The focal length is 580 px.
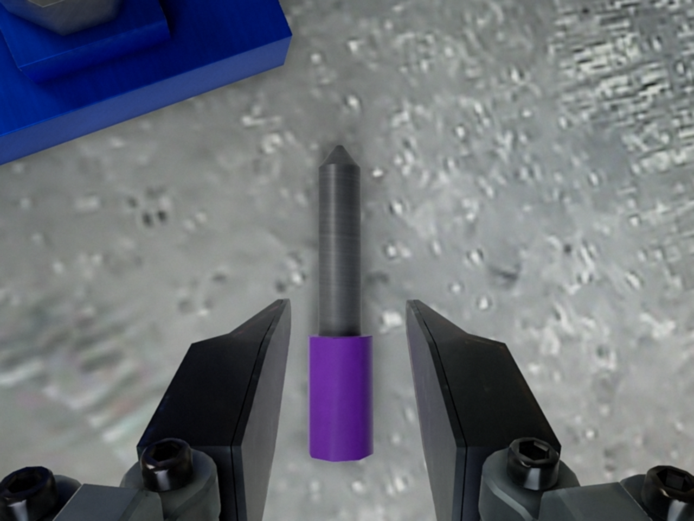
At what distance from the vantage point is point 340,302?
0.154m

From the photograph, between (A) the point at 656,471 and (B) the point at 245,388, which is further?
(B) the point at 245,388

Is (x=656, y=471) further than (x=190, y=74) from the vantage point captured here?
No

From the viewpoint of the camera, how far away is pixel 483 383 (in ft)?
0.266

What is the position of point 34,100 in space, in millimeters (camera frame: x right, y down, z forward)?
(-71, -36, 131)

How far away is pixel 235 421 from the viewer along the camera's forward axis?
0.238 feet

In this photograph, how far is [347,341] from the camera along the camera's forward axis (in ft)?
0.496

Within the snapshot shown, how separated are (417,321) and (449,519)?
0.129 feet

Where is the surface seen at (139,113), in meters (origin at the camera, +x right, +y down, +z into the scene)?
(-0.055, -0.039, 0.153)

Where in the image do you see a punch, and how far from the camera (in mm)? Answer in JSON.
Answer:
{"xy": [341, 329], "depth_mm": 154}

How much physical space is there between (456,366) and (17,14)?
0.111 metres

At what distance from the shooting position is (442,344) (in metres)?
0.092

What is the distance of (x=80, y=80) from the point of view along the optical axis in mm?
133

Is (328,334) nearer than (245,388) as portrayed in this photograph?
No

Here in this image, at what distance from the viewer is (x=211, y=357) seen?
8.8cm

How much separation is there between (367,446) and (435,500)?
70mm

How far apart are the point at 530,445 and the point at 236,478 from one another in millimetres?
35

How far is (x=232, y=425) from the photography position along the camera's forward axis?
0.235ft
